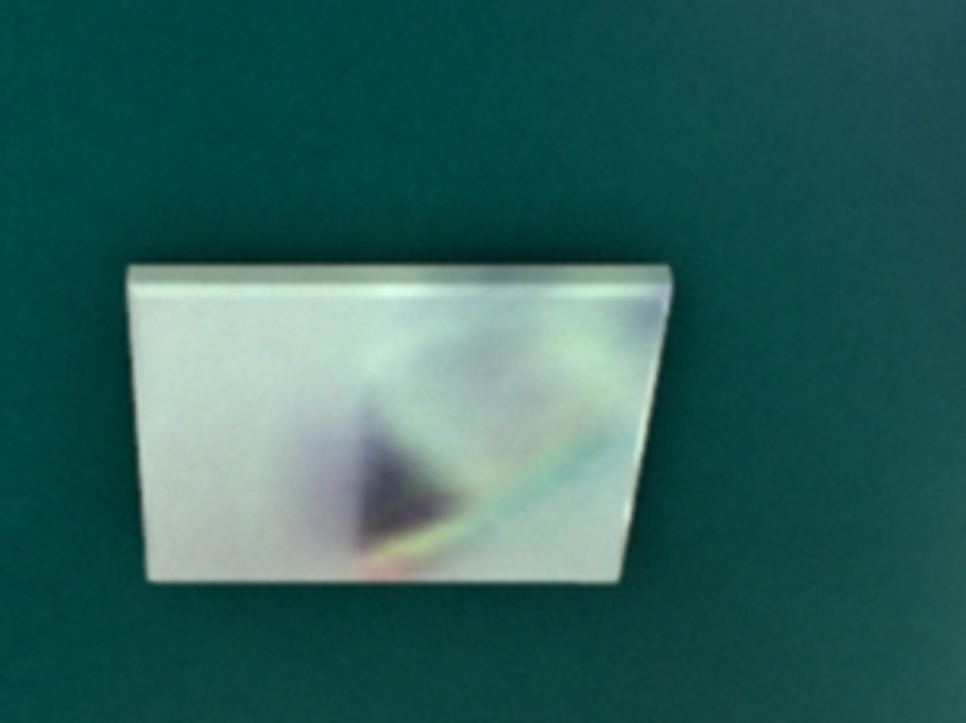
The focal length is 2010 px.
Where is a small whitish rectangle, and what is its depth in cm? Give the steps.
Pixel: (487, 386)
Opposite edges: (136, 423), (647, 423)
Size in pixels = 647 - 136 = 511 px
Real size ~ 3.4 cm
Distance = focal length * real size / size in pixels = 2010 * 3.4 / 511 = 13.4 cm
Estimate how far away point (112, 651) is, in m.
0.16
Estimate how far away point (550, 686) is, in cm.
15.9
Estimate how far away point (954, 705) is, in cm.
16.0
